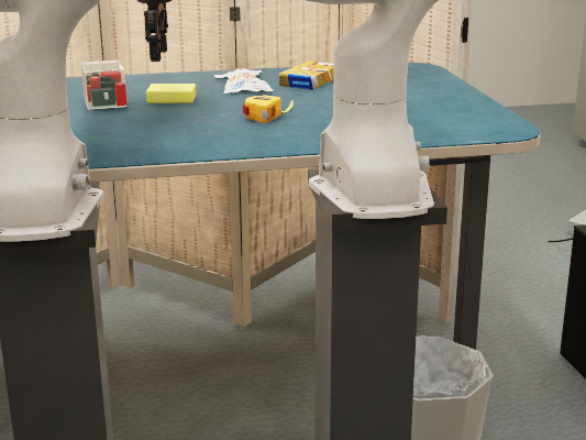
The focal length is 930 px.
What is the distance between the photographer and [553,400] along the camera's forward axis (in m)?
2.215

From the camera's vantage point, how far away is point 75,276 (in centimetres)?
137.3

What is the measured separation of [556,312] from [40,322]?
1680mm

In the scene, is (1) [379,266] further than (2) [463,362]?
No

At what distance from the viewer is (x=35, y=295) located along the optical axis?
137.4 cm

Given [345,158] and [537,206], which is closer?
[345,158]

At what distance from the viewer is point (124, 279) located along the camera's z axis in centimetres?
280.0

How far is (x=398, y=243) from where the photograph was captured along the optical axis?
143.6 cm

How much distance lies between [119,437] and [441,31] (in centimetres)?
125.2

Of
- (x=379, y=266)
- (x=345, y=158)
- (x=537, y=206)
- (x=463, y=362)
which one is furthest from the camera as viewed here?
(x=537, y=206)

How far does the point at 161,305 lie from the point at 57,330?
4.265 ft

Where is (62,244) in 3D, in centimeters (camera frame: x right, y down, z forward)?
(-31.4, 3.4, 127.5)

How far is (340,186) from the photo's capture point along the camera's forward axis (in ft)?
4.565

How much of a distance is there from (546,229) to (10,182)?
232.0 centimetres

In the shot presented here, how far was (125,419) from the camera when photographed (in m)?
2.161

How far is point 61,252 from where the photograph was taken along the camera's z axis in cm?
135.6

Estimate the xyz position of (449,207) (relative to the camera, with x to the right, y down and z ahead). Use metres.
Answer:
(0.414, -0.034, 2.462)
